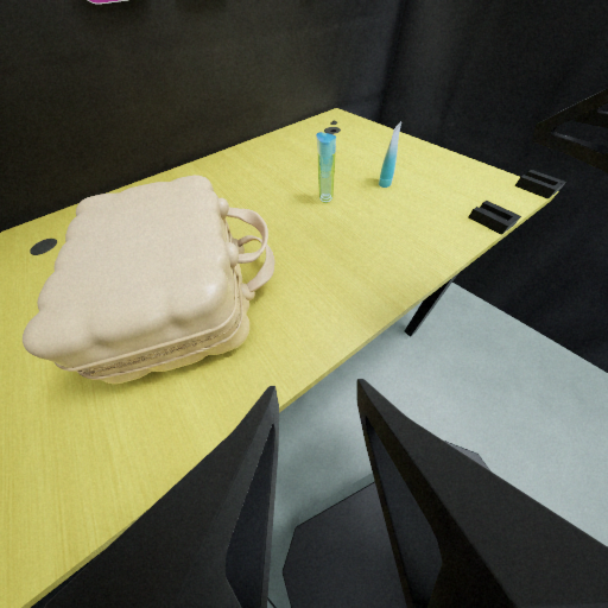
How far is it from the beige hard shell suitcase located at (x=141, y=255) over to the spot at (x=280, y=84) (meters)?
0.767 meters
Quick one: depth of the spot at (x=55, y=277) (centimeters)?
28.7 centimeters
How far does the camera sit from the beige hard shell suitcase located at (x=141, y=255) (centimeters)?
29.9 centimeters
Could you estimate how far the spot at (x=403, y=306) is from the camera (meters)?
0.399 meters
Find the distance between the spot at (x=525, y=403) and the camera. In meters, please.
0.964 meters
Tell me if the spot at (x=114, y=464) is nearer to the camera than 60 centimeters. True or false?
True
